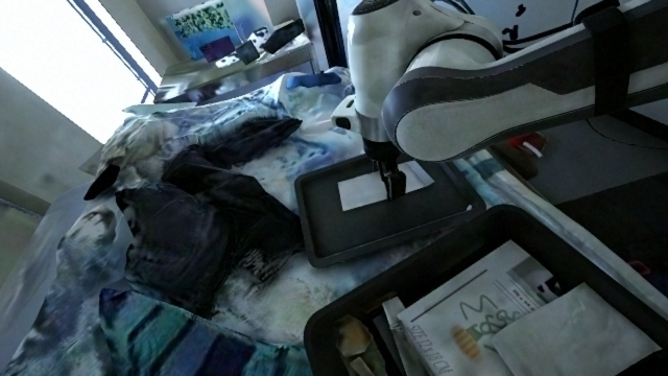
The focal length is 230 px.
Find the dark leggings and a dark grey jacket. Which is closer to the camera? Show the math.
Dark leggings: at (217, 154), depth ≈ 67.5 cm
Dark grey jacket: at (193, 262), depth ≈ 43.6 cm
Comparison: 43.6 < 67.5
Closer: dark grey jacket
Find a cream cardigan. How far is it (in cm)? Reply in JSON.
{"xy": [138, 146], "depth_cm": 64.9}
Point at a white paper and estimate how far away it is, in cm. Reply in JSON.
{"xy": [568, 338], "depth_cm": 26.9}
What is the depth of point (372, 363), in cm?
31.6
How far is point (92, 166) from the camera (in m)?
0.843
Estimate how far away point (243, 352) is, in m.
0.373
